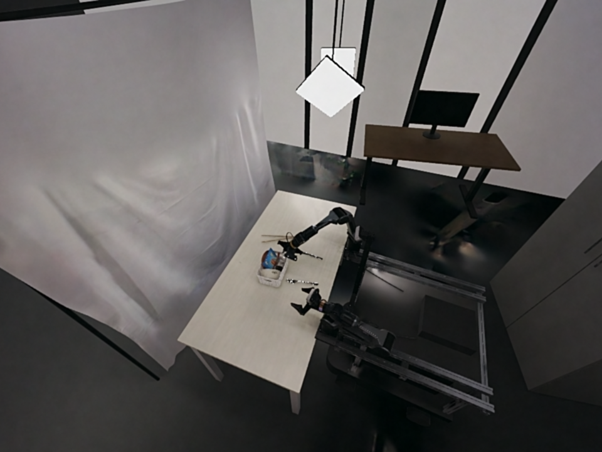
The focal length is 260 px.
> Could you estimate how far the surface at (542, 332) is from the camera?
~1.81 m
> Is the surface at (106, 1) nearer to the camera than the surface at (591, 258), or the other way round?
The surface at (106, 1)
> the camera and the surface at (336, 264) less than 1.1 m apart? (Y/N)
N
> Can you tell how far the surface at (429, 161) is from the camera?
~2.69 m
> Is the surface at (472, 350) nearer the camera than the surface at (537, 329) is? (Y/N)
Y
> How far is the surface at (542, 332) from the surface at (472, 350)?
~0.92 m
